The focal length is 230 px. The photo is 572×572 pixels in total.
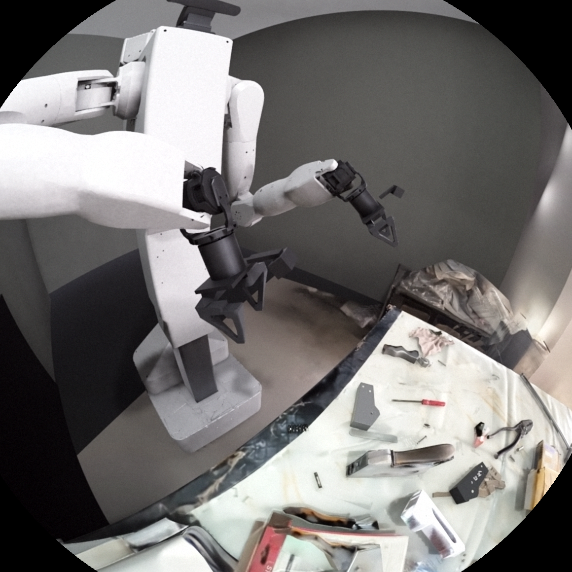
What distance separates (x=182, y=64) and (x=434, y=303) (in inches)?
69.35

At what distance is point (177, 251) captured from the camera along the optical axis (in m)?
0.553

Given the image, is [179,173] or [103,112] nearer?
[179,173]

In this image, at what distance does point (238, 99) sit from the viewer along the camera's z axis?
0.479 metres

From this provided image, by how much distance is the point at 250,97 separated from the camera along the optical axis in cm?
49.2

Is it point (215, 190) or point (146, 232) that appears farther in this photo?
point (146, 232)

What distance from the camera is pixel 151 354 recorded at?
89.7cm

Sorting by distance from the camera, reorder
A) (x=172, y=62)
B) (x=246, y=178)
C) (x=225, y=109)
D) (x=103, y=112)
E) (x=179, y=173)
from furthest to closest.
1. (x=246, y=178)
2. (x=225, y=109)
3. (x=103, y=112)
4. (x=172, y=62)
5. (x=179, y=173)

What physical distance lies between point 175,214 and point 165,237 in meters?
0.327

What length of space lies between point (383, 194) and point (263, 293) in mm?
392

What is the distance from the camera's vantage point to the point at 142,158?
0.605ft

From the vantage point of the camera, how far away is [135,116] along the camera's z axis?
0.349 meters

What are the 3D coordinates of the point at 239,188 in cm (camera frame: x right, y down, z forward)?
(-16.2, -34.6, 75.1)

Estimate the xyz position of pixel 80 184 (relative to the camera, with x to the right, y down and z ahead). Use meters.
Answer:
(-0.193, -0.098, 0.141)

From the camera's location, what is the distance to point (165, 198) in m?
0.210

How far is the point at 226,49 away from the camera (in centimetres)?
30.9

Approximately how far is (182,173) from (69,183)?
0.436 feet
